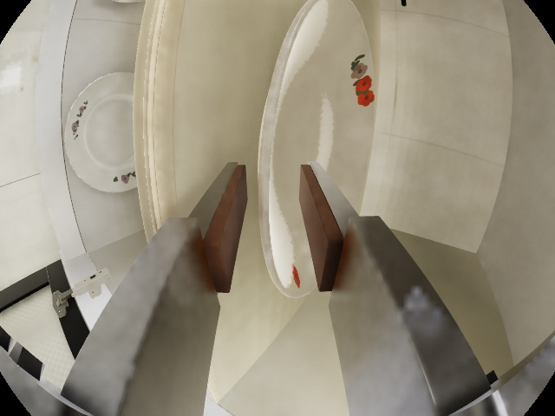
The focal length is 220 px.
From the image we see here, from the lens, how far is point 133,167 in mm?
342

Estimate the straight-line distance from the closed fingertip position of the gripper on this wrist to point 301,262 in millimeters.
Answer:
83

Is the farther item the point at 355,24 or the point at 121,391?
the point at 355,24

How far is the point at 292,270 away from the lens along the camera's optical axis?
0.128m

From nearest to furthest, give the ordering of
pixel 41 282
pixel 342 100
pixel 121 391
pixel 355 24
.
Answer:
pixel 121 391 → pixel 355 24 → pixel 342 100 → pixel 41 282

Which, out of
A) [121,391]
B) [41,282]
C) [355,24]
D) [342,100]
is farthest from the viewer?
[41,282]

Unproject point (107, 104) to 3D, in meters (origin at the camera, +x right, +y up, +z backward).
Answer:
(-0.292, 0.178, -0.273)

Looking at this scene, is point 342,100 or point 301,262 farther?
point 342,100

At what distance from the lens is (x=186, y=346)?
2.6cm

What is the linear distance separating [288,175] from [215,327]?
107mm

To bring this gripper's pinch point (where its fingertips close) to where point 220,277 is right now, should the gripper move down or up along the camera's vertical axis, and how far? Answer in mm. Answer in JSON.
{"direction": "down", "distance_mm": 24}

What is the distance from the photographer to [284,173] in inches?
5.17

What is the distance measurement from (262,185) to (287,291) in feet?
0.205

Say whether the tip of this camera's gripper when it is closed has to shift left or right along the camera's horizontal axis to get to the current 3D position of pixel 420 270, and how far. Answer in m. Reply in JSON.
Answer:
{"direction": "right", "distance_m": 0.021}

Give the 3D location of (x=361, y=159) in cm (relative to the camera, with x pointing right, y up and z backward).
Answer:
(9.0, 5.2, -22.3)

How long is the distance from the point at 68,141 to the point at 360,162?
0.403 metres

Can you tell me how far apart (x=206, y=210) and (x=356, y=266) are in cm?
3.4

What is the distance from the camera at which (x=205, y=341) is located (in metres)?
0.035

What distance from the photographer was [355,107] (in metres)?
0.192

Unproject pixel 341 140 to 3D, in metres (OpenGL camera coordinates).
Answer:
(0.062, 0.066, -0.205)

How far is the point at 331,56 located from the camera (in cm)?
13.3

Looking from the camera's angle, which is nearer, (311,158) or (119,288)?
(119,288)

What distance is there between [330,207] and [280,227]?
8.5 cm

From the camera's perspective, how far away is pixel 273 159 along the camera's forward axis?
0.115 metres

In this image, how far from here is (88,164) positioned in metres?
0.263

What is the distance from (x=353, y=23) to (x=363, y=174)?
6.13 inches

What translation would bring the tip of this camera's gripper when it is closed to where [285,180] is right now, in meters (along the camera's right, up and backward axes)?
(0.007, 0.007, -0.052)
